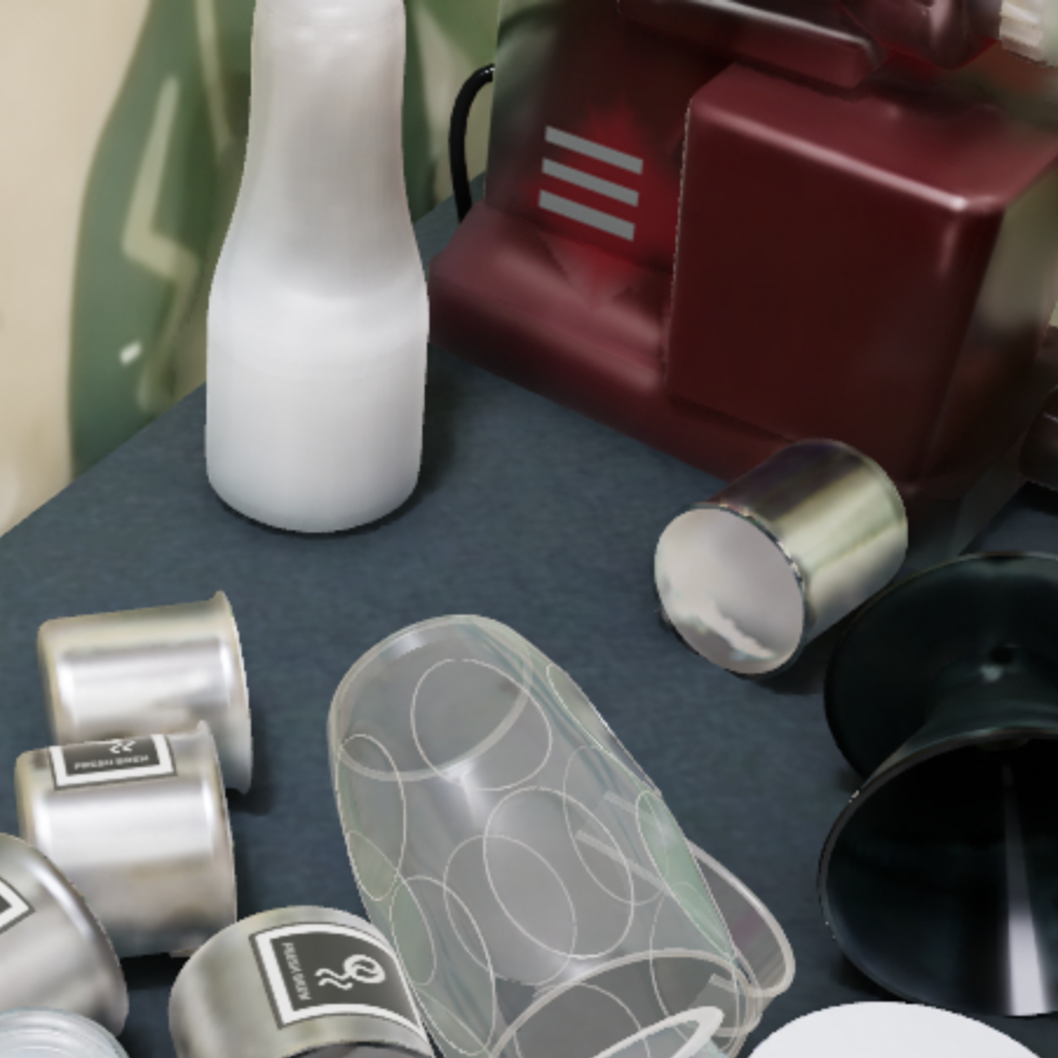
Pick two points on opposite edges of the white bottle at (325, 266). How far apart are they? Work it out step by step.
Actual size: about 5.9 cm
Endpoints: (215, 266), (421, 266)
Size in the image = 421 - 215 = 206 px
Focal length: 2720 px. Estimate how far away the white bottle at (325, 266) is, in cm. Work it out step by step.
Depth = focal length * actual size / size in the image = 2720 * 5.9 / 206 = 77.9 cm
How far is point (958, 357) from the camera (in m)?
0.762
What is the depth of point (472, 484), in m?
0.839
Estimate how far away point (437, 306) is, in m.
0.883
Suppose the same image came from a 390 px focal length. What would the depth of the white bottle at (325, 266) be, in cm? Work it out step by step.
Depth = focal length * actual size / size in the image = 390 * 5.9 / 206 = 11.2 cm
